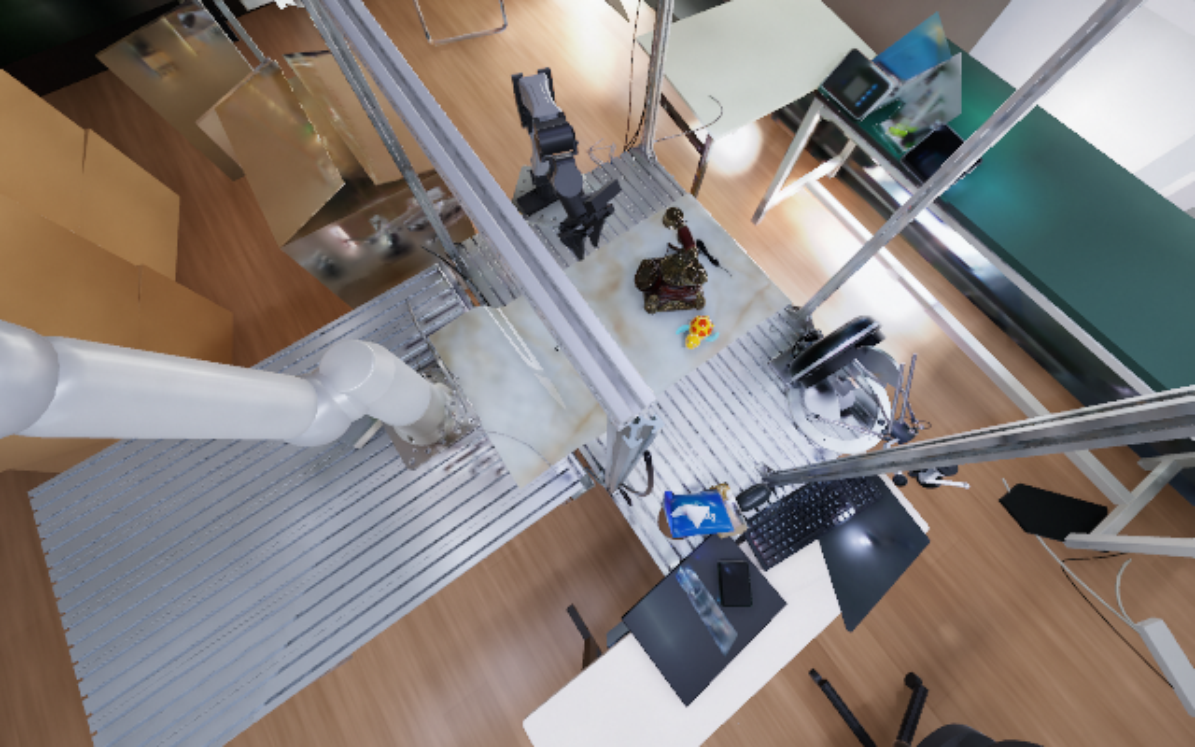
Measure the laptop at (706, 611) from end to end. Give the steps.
Physical size ~ 33.9 cm
Edge pixels: (653, 662), (756, 566)
Apparent size = sqrt((756 - 653)**2 + (662 - 566)**2) = 141 px
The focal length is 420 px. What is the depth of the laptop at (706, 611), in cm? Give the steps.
Depth = focal length * physical size / apparent size = 420 * 33.9 / 141 = 101.0 cm
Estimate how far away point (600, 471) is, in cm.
114.8
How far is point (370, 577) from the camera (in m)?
1.008
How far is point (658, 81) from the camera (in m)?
1.231
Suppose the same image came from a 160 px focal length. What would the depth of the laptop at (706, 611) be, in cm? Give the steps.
Depth = focal length * physical size / apparent size = 160 * 33.9 / 141 = 38.5 cm
